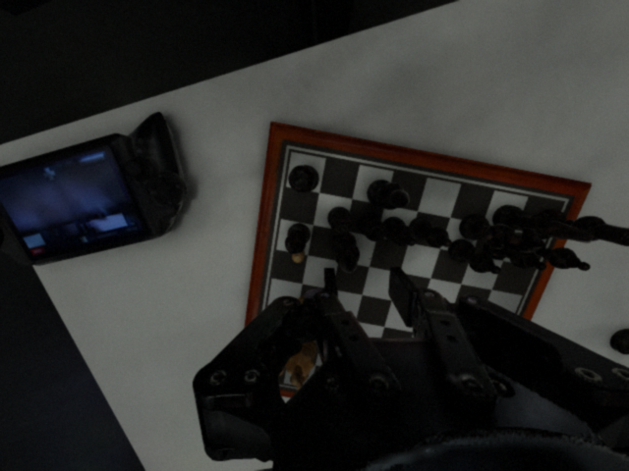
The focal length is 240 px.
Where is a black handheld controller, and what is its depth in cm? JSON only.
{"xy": [107, 207], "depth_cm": 27.1}
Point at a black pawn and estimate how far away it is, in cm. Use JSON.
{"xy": [564, 254], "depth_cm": 23.8}
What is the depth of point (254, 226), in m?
0.31
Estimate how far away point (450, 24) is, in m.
0.25
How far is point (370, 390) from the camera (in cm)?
6.5
